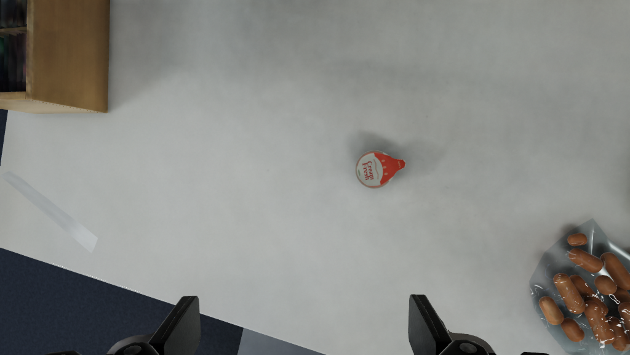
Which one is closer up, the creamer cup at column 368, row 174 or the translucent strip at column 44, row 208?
The creamer cup.
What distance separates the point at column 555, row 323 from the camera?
347 millimeters.
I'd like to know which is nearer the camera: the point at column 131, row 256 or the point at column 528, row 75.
The point at column 528, row 75.
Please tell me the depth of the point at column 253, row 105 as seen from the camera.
439 millimeters.
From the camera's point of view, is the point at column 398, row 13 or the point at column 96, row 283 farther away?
The point at column 96, row 283.
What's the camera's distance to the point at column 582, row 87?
354 millimeters.
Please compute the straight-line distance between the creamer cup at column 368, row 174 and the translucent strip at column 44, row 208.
410 millimeters.
